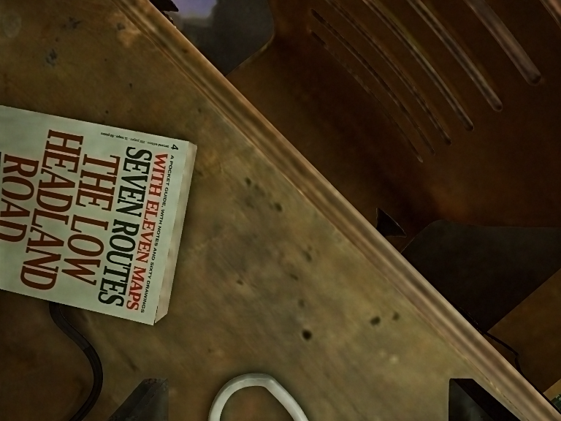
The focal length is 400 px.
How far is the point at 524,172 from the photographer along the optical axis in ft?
0.937

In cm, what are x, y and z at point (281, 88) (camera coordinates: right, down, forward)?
(0.2, -18.1, 58.7)

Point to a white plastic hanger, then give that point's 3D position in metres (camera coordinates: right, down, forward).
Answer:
[214, 413], at (-0.039, 0.121, 0.236)

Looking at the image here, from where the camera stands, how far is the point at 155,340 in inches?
9.72

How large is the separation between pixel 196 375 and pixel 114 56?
202 mm

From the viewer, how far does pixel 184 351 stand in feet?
0.801

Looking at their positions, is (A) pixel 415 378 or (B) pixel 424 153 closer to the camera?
(A) pixel 415 378

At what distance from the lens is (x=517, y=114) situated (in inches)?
10.48

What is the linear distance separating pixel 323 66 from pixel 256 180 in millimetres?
324

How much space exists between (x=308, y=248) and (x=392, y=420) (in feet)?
0.358

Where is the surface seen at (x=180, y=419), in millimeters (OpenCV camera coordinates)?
(-62, 130, 247)

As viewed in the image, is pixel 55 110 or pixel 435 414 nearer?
pixel 435 414

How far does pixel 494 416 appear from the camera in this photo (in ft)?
0.317

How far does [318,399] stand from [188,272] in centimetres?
10.8

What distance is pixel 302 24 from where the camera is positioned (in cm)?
46.3

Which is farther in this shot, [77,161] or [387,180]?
[387,180]

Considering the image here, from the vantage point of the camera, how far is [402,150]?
0.471 meters

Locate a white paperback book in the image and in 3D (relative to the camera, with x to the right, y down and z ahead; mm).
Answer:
(61,239), at (-128, 17, 231)

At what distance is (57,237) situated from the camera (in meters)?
0.231
